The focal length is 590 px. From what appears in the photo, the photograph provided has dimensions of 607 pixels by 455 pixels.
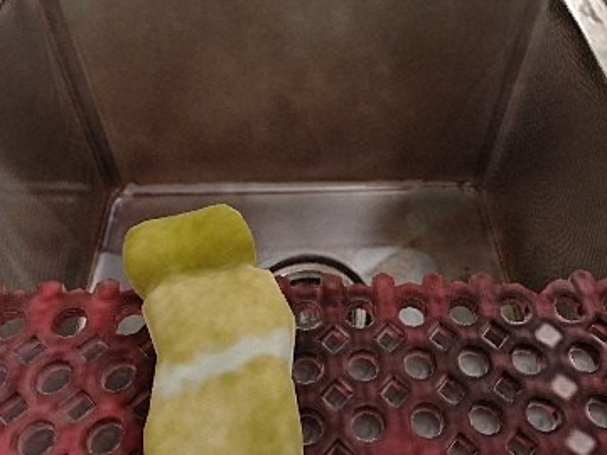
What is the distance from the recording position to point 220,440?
7.69 inches

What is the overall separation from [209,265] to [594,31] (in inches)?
13.30

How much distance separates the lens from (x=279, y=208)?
0.633m

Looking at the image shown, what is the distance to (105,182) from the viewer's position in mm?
621

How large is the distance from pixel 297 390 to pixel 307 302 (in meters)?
0.039

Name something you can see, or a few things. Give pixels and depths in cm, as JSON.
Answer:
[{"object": "yellow sponge", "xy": [255, 449], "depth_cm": 19.3}]

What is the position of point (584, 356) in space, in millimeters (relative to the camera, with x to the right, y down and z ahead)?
(124, 56, 252)

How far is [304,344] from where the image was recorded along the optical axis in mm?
251

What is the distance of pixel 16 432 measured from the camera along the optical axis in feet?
0.769

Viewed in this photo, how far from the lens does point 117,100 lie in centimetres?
55.0

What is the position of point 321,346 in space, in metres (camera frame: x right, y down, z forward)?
(0.009, 0.048, 0.250)

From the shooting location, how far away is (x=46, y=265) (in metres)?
0.493

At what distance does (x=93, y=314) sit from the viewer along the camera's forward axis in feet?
0.858

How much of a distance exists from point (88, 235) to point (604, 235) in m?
0.448

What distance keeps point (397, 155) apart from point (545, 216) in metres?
0.182
